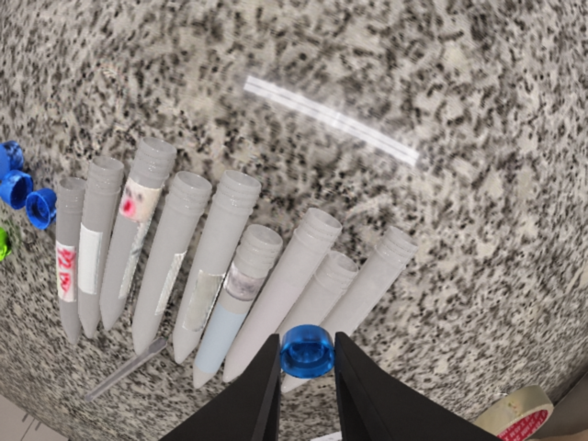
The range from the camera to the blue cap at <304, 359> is 10.8cm.
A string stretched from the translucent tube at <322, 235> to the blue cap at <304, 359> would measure 4.9cm.
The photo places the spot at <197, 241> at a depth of 13.9cm.
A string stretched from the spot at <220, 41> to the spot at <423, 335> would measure 18.6cm.
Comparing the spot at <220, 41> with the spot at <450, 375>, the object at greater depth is the spot at <450, 375>.
